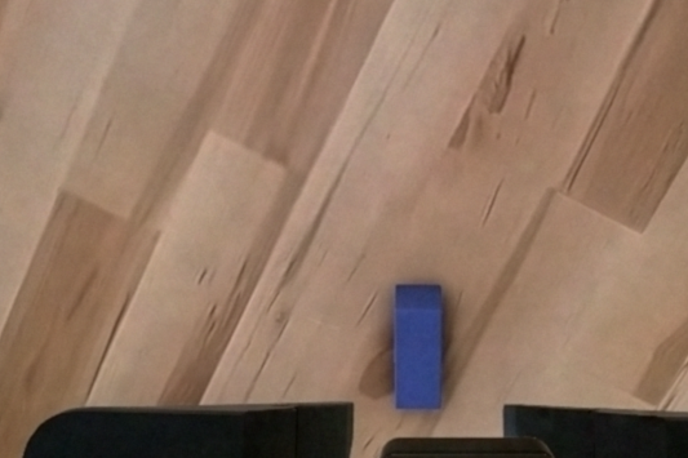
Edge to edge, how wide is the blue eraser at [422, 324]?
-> 1.9 cm.
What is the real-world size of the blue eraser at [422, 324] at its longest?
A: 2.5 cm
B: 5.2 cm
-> B
